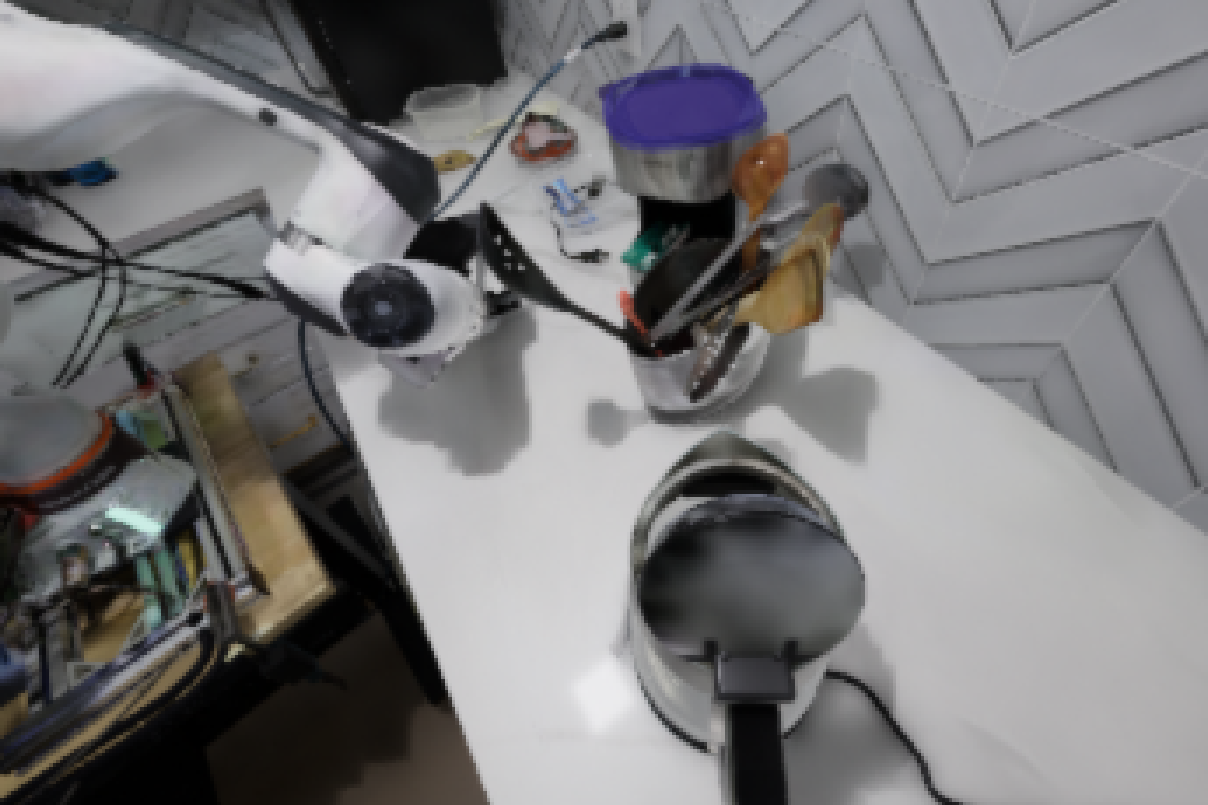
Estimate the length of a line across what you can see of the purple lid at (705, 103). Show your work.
True size: about 17.4 cm
Edges: (606, 120), (759, 95)
Apparent size = sqrt((759 - 606)^2 + (120 - 95)^2) = 155 px
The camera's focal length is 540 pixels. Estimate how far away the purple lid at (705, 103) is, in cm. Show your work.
Depth = focal length * true size / apparent size = 540 * 17.4 / 155 = 60.6 cm
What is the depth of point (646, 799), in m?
0.413
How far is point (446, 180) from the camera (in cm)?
103.7
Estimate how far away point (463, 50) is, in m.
1.183
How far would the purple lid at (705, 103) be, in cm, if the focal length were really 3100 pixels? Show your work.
Depth = focal length * true size / apparent size = 3100 * 17.4 / 155 = 348.0 cm
